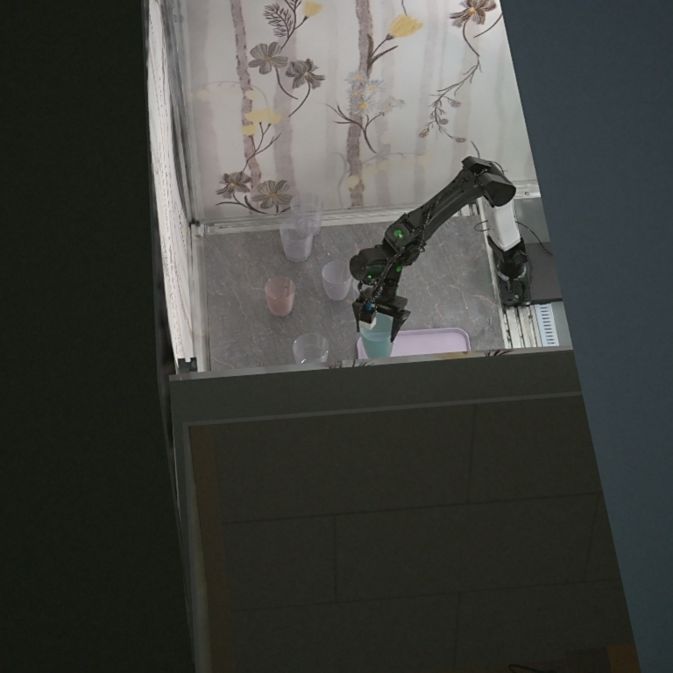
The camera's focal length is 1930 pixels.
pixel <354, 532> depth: 3.69 m.
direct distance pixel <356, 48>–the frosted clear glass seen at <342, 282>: 0.58 m.
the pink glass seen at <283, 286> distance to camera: 4.70 m.
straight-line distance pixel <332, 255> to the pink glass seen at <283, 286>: 0.19 m.
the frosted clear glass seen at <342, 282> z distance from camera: 4.75 m.
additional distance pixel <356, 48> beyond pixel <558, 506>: 0.87 m.
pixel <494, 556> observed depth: 3.80 m.
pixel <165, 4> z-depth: 4.35 m.
